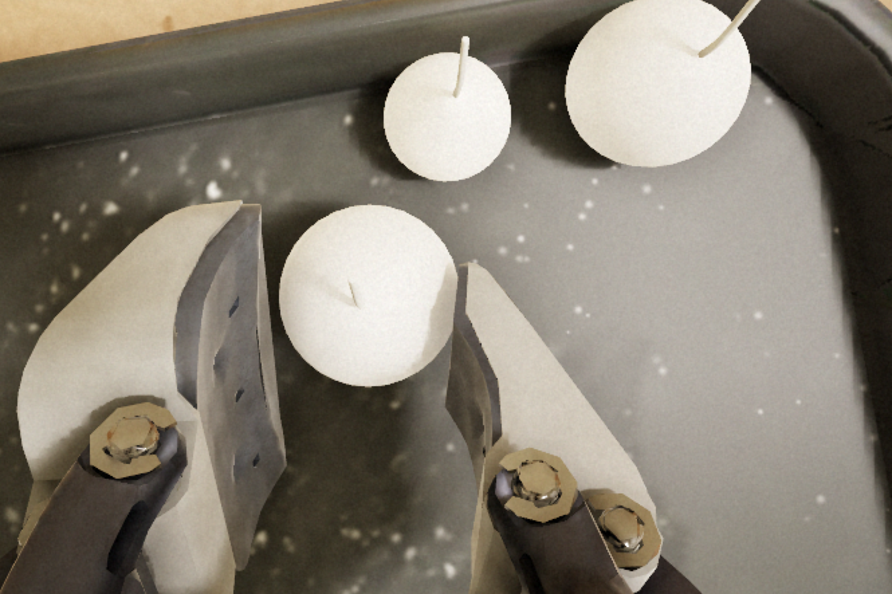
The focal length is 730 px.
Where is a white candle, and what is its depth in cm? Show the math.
Position in the image: (440, 133)
Endpoints: (390, 146), (503, 87)
Size in pixels = √((503 − 390)² + (146 − 87)²) = 127 px
True size ≈ 2.4 cm
Depth = focal length × true size ÷ size in pixels = 730 × 2.4 ÷ 127 = 13.8 cm
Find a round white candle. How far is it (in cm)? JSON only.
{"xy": [350, 330], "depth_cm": 10.9}
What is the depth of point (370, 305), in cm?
10.8
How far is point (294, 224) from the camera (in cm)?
15.6
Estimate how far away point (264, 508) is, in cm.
15.4
